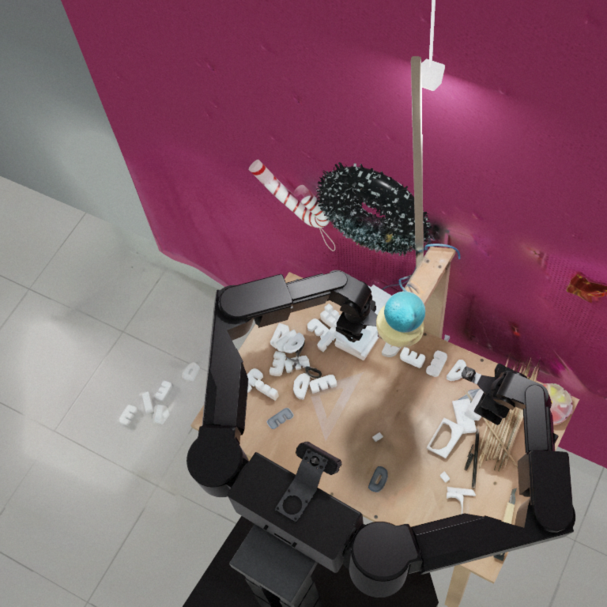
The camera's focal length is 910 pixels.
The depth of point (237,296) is 2.09 meters.
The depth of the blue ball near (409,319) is 1.96 meters.
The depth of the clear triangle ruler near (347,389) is 2.38 meters.
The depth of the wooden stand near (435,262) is 2.13 meters.
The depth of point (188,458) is 1.94 meters.
